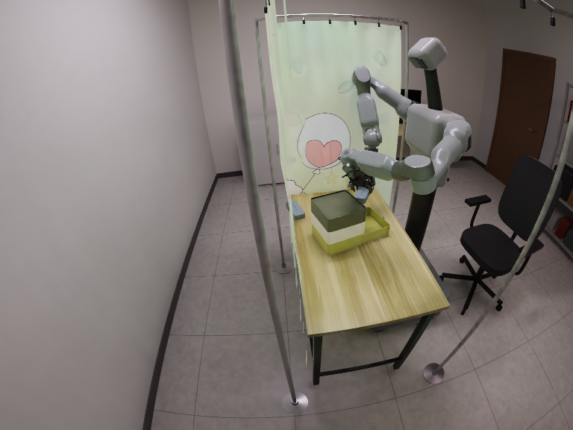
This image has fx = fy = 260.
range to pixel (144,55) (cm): 150.8
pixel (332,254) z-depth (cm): 119.1
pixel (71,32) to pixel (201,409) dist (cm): 219.3
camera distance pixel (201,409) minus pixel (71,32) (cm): 46.2
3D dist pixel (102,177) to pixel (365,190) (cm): 144.8
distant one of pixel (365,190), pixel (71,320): pixel (365,190)
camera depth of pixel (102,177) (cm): 113.1
